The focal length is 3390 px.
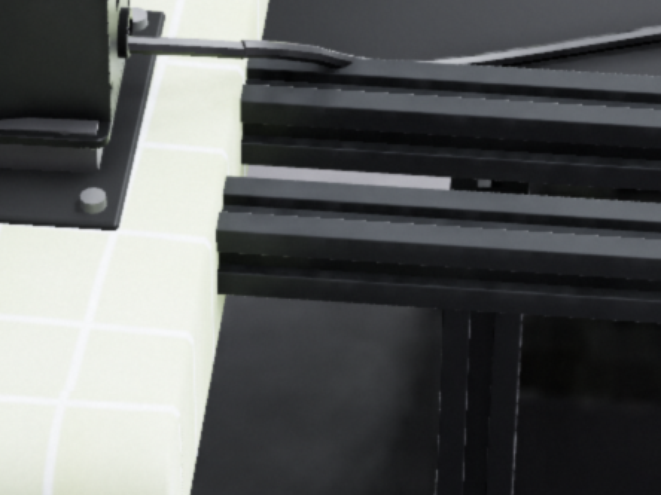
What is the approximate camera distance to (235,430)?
1881 mm

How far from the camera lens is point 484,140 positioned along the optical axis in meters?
1.226

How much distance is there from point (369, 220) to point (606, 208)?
0.082 m

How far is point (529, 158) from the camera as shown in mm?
1225

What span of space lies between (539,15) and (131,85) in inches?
6.96

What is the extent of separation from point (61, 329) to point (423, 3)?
255 millimetres

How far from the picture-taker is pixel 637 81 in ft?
4.028

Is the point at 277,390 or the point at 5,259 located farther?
the point at 277,390

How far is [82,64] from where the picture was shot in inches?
45.36

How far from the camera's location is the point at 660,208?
1173 mm

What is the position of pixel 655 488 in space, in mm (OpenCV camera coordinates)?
(138, 103, 1441)

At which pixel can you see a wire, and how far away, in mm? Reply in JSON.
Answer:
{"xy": [569, 51], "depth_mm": 1273}

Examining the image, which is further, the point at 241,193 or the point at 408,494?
the point at 408,494

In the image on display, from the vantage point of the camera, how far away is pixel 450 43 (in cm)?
128.4

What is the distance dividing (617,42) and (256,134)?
0.478ft

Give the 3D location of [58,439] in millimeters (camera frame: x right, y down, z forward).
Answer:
(-86, 61, 1080)

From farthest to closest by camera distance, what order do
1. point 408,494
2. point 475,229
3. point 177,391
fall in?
point 408,494, point 475,229, point 177,391

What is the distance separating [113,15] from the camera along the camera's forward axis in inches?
45.56
